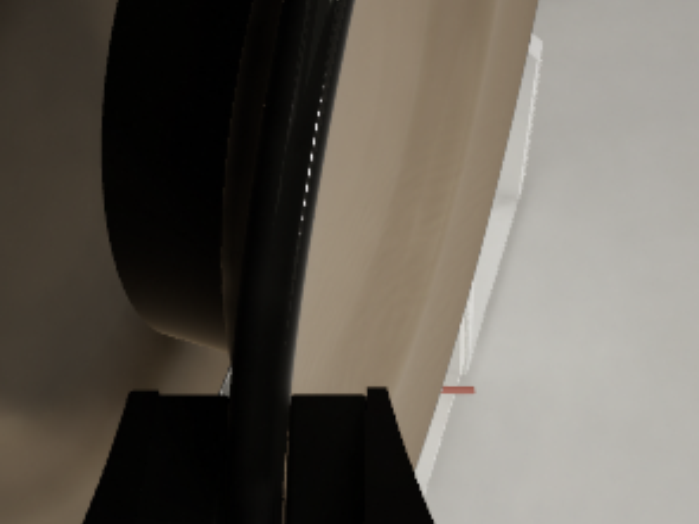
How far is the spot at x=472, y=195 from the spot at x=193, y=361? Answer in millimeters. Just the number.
113
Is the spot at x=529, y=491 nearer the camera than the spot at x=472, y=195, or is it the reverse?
spot at x=472, y=195
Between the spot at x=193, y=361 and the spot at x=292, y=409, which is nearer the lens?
spot at x=292, y=409
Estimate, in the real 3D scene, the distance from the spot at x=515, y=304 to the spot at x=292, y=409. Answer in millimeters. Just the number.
571
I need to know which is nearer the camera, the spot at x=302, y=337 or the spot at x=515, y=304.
spot at x=302, y=337
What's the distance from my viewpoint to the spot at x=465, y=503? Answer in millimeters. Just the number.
616
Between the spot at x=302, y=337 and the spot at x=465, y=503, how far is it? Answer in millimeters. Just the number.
452
